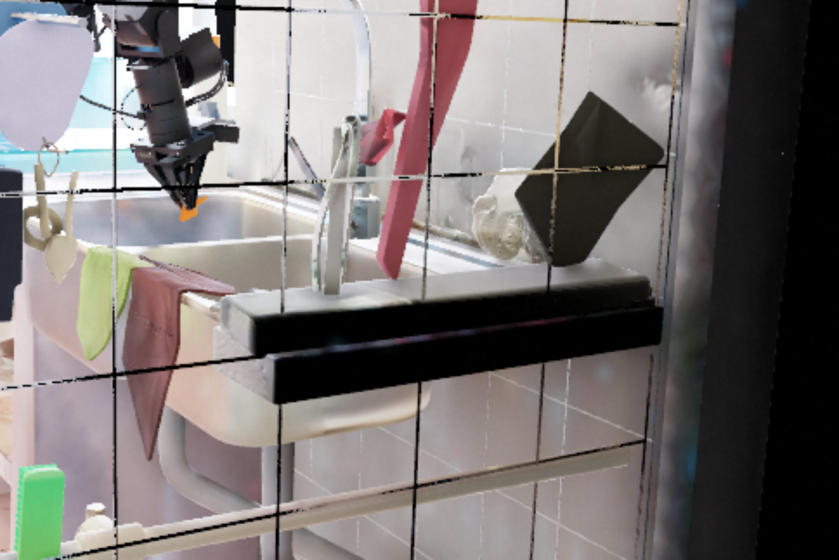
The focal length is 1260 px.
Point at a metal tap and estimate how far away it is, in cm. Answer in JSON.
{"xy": [363, 44], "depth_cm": 158.7}
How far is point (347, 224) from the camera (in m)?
1.138
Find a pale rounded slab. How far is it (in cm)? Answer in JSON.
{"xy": [44, 54], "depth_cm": 103.7}
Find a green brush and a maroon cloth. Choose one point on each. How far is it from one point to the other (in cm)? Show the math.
Green brush: at (49, 503), depth ≈ 100.6 cm
Maroon cloth: at (160, 302), depth ≈ 127.3 cm
Offset across the image ≈ 15.3 cm
Depth offset = 127.3 - 100.6 = 26.7 cm
Straight-line distance = √(offset across the image² + depth offset²) = √(15.3² + 26.7²) = 30.8 cm
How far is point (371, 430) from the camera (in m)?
1.838
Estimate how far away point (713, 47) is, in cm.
125.0
